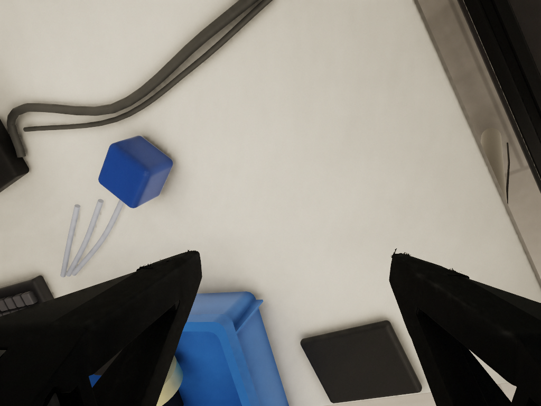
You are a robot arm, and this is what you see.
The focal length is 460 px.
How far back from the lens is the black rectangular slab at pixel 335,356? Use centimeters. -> 40.8
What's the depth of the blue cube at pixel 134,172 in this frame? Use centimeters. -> 38.9
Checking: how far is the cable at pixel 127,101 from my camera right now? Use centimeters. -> 40.8
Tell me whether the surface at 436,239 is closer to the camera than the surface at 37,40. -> yes
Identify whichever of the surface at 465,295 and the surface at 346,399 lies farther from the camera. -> surface at 346,399
